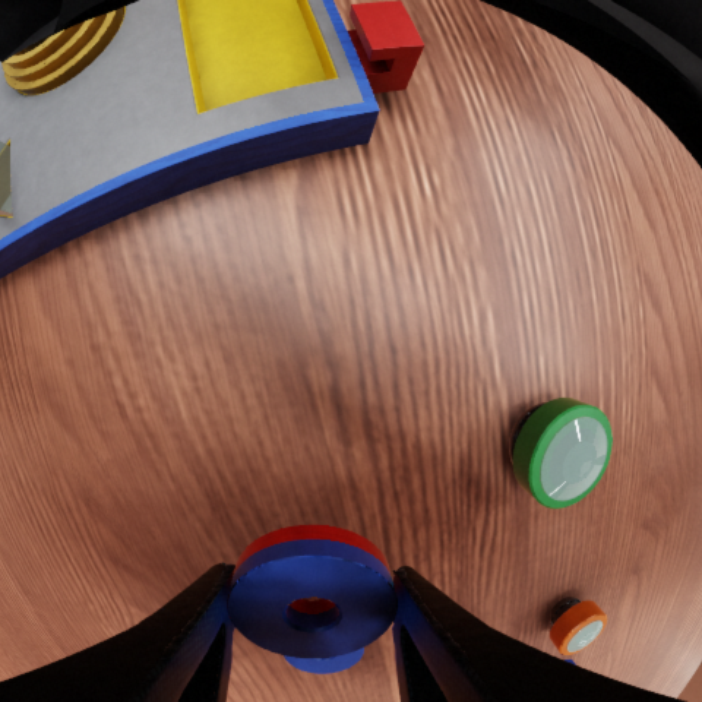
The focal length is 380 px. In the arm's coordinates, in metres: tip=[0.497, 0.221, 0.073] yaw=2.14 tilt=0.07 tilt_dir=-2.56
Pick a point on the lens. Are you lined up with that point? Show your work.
Lens: at (541, 449)
Going straight down, the gripper lands at: (312, 482)
Offset right in the picture ~ 0.078 m
Offset up in the picture ~ 0.020 m
Picture right, in the arm's axes = (cos(yaw), sin(yaw)) = (cos(2.14), sin(2.14)) = (-0.539, 0.842)
Picture up, in the arm's axes = (-sin(yaw), cos(yaw)) = (-0.842, -0.539)
Move = offset right * picture right + offset up * picture up = 0.078 * (-0.539, 0.842) + 0.020 * (-0.842, -0.539) = (-0.059, 0.055) m
Goal = tip + move = (0.497, 0.221) + (-0.059, 0.055) = (0.438, 0.276) m
Length of the move = sqrt((-0.059)**2 + 0.055**2) = 0.081 m
Lined up (within 0.02 m)? 0.081 >= 0.02, so no
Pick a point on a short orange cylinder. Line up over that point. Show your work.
Short orange cylinder: at (572, 633)
Going straight down, the gripper lands at: (312, 482)
Offset right in the picture ~ 0.132 m
Offset up in the picture ~ -0.091 m
Picture right, in the arm's axes = (cos(yaw), sin(yaw)) = (cos(2.14), sin(2.14)) = (-0.539, 0.842)
Picture up, in the arm's axes = (-sin(yaw), cos(yaw)) = (-0.842, -0.539)
Move = offset right * picture right + offset up * picture up = 0.132 * (-0.539, 0.842) + (-0.091) * (-0.842, -0.539) = (0.005, 0.160) m
Goal = tip + move = (0.497, 0.221) + (0.005, 0.160) = (0.502, 0.381) m
Length of the move = sqrt(0.005**2 + 0.160**2) = 0.160 m
Lined up already (within 0.02 m)? 0.160 >= 0.02, so no
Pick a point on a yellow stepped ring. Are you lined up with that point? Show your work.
Yellow stepped ring: at (82, 43)
Going straight down, the gripper lands at: (312, 482)
Offset right in the picture ~ -0.087 m
Offset up in the picture ~ 0.168 m
Picture right, in the arm's axes = (cos(yaw), sin(yaw)) = (cos(2.14), sin(2.14)) = (-0.539, 0.842)
Picture up, in the arm's axes = (-sin(yaw), cos(yaw)) = (-0.842, -0.539)
Move = offset right * picture right + offset up * picture up = -0.087 * (-0.539, 0.842) + 0.168 * (-0.842, -0.539) = (-0.095, -0.164) m
Goal = tip + move = (0.497, 0.221) + (-0.095, -0.164) = (0.402, 0.057) m
Length of the move = sqrt((-0.095)**2 + (-0.164)**2) = 0.190 m
Lined up (within 0.02 m)? 0.190 >= 0.02, so no
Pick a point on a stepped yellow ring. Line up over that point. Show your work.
Stepped yellow ring: at (59, 76)
Going straight down, the gripper lands at: (312, 482)
Offset right in the picture ~ -0.096 m
Offset up in the picture ~ 0.155 m
Picture right, in the arm's axes = (cos(yaw), sin(yaw)) = (cos(2.14), sin(2.14)) = (-0.539, 0.842)
Picture up, in the arm's axes = (-sin(yaw), cos(yaw)) = (-0.842, -0.539)
Move = offset right * picture right + offset up * picture up = -0.096 * (-0.539, 0.842) + 0.155 * (-0.842, -0.539) = (-0.079, -0.164) m
Goal = tip + move = (0.497, 0.221) + (-0.079, -0.164) = (0.418, 0.057) m
Length of the move = sqrt((-0.079)**2 + (-0.164)**2) = 0.182 m
Lined up already (within 0.02 m)? 0.182 >= 0.02, so no
